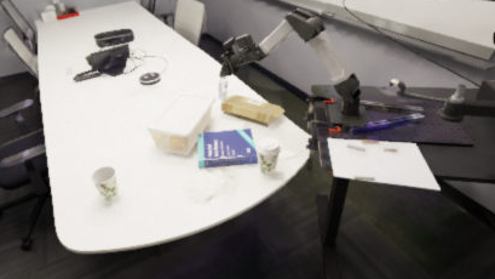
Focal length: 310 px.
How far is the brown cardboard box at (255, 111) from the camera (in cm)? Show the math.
Real size ~ 29.2 cm
Endpoints: (221, 103), (277, 117)
Size in the image = sqrt((277 - 221)**2 + (117 - 103)**2) = 58 px
Distance = focal length * real size / size in the image = 310 * 29.2 / 58 = 156.1 cm
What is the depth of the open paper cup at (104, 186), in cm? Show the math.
Real size ~ 12.7 cm
Endpoints: (102, 167), (107, 202)
Size in the image = sqrt((107 - 102)**2 + (202 - 167)**2) = 35 px
Distance = focal length * real size / size in the image = 310 * 12.7 / 35 = 112.5 cm
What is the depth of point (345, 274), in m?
1.588
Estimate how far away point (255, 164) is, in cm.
127.6
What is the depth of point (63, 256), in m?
1.794
